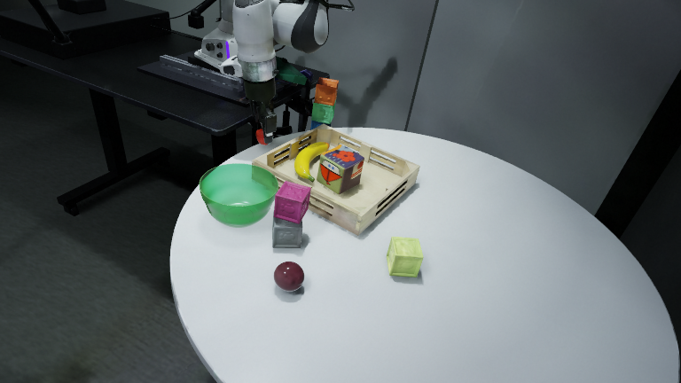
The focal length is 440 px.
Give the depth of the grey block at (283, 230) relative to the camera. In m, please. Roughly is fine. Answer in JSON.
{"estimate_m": 0.8}
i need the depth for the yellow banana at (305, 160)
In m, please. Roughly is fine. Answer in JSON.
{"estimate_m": 1.1}
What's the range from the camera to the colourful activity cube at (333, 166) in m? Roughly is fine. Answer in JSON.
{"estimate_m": 1.0}
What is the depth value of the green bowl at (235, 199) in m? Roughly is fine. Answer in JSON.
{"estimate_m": 0.9}
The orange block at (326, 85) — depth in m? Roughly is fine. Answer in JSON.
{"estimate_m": 1.1}
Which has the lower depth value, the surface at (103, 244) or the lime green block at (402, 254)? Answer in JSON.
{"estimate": "lime green block at (402, 254)"}
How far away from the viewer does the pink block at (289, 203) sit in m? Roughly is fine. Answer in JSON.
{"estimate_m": 0.8}
